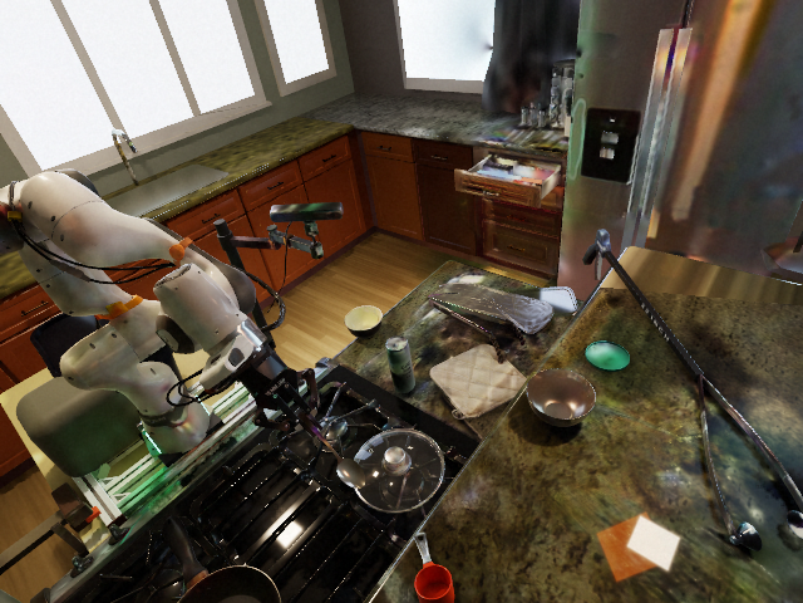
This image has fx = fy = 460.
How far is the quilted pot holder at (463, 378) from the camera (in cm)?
124.6
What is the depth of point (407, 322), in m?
1.42
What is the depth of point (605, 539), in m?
0.70
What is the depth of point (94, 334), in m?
1.00
